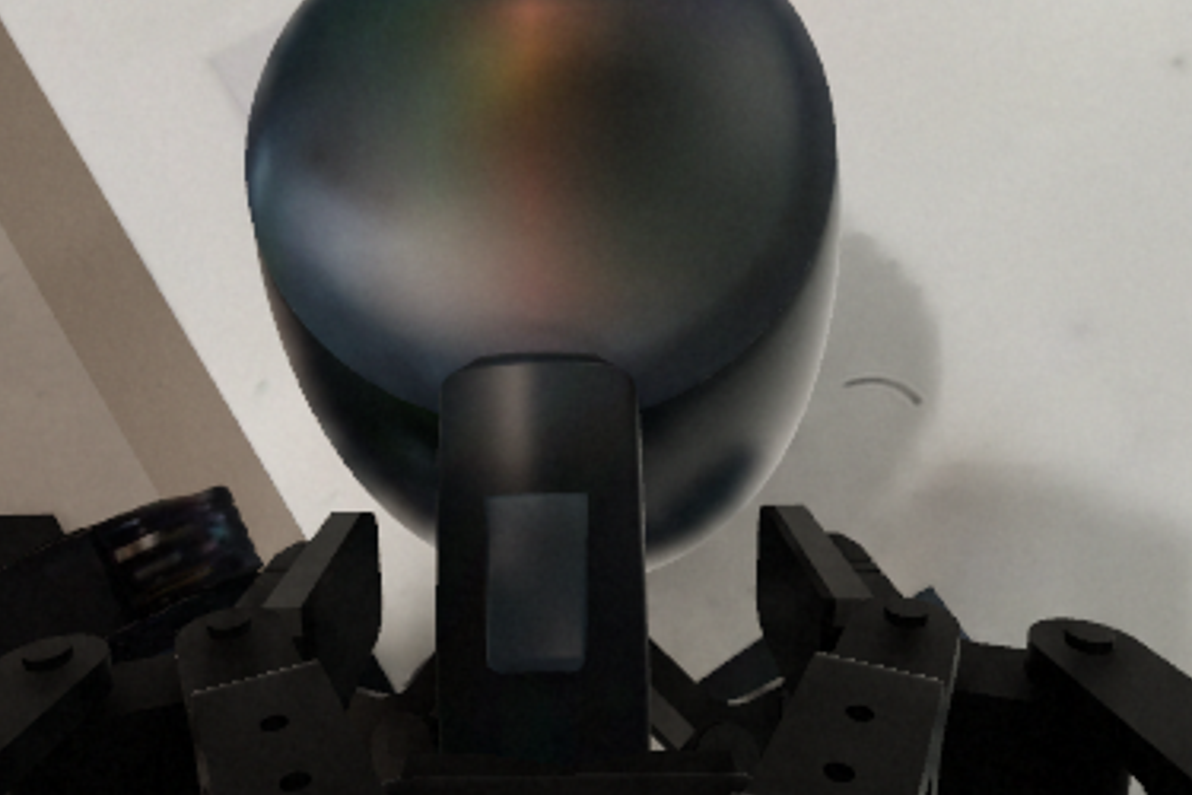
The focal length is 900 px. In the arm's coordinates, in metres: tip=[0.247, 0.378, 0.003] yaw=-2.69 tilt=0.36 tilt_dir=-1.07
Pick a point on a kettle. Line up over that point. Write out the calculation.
Kettle: pixel (465, 141)
Going straight down, the gripper lands at: (569, 560)
Error right in the picture ≈ -0.017 m
Error up in the picture ≈ 0.074 m
Picture right, in the arm's axes = (cos(yaw), sin(yaw)) = (cos(-2.69), sin(-2.69)) = (-0.900, -0.436)
Picture up, in the arm's axes = (-sin(yaw), cos(yaw)) = (0.436, -0.900)
Move = error right * picture right + error up * picture up = -0.017 * (-0.900, -0.436) + 0.074 * (0.436, -0.900) = (0.048, -0.059) m
Target = tip + move = (0.247, 0.378) + (0.048, -0.059) = (0.295, 0.319) m
Distance to move = sqrt(0.048^2 + (-0.059)^2) = 0.076 m
Lined up before the move (within 0.02 m)? 0.076 >= 0.02, so no
